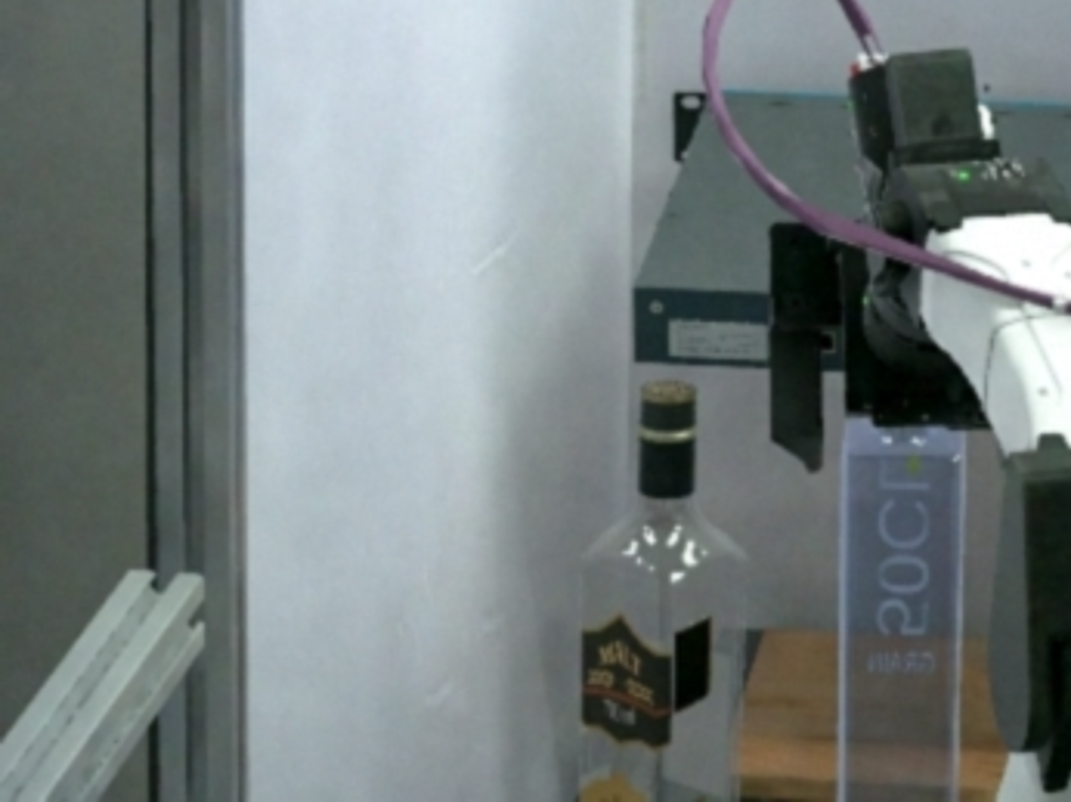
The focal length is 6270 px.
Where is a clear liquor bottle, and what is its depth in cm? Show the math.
Location: (673, 747)
Edges: (582, 612), (745, 616)
Size in pixels = √((745 - 582)² + (616 - 612)²) = 163 px
Physical size ≈ 8.1 cm
Depth = focal length · physical size / size in pixels = 6270 · 8.1 / 163 = 311.6 cm
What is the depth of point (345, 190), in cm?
284.3
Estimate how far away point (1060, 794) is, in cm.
259.7
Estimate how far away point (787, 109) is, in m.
3.41
